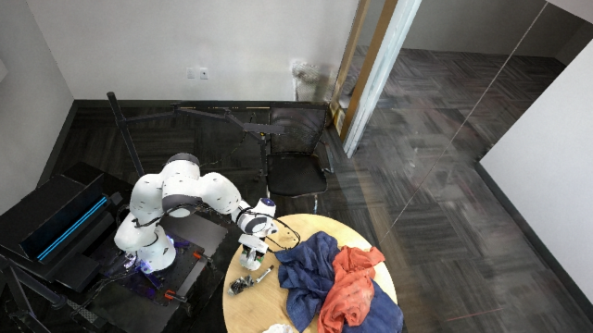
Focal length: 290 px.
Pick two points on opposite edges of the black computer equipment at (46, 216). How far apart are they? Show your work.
Physical size ~ 48.3 cm
Edges: (6, 247), (103, 175)
Size in pixels = sqrt((103 - 6)**2 + (247 - 175)**2) = 121 px
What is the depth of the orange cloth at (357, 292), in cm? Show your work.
Physical size ~ 22.4 cm
Edges: (332, 286), (373, 296)
Size in pixels = sqrt((373 - 332)**2 + (296 - 286)**2) = 42 px
Depth = focal length * physical size / size in pixels = 290 * 22.4 / 42 = 154.7 cm
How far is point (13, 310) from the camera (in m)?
1.851
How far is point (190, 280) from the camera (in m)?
1.385
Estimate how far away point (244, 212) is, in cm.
122.4
